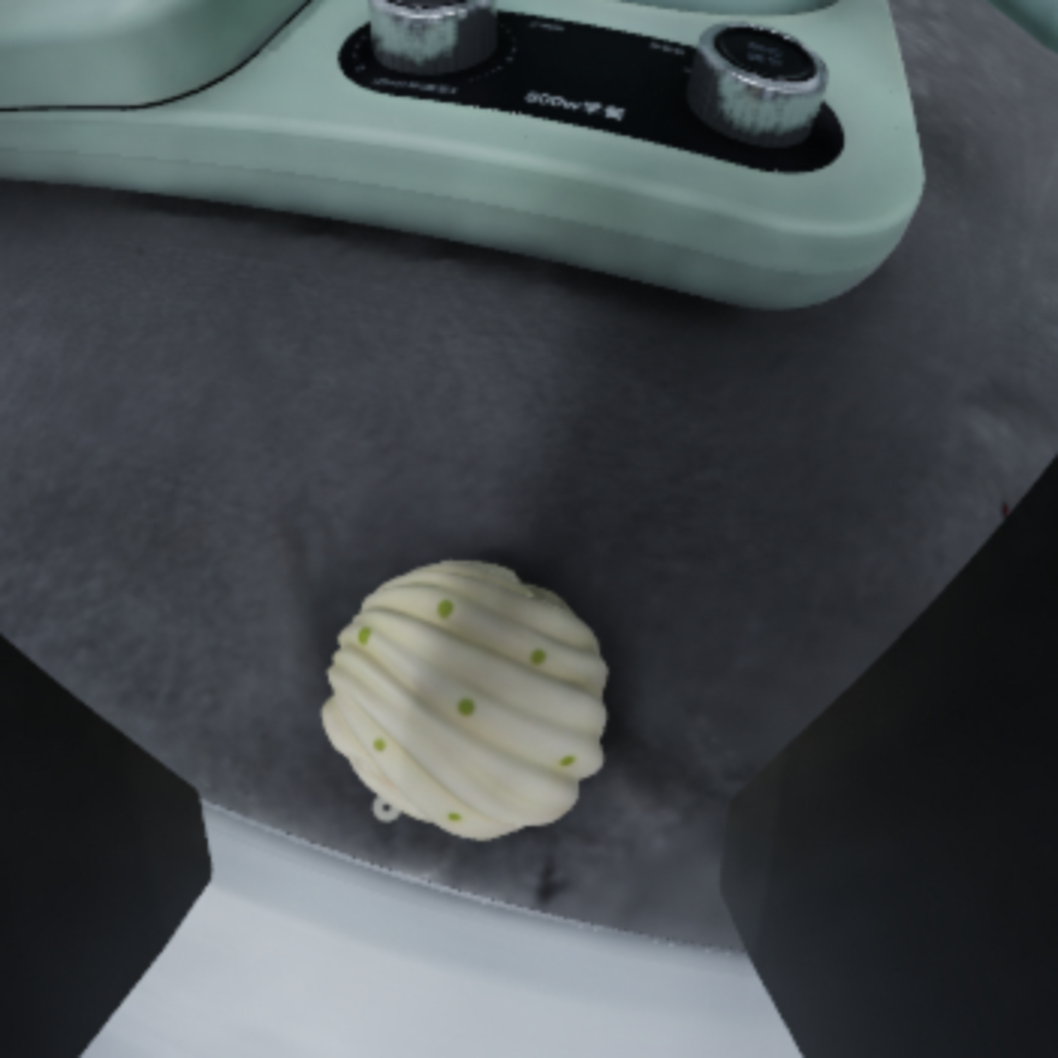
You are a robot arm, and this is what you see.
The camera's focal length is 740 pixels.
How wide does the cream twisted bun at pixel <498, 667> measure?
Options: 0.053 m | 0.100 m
0.053 m
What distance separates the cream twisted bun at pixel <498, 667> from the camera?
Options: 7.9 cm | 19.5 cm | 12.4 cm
12.4 cm
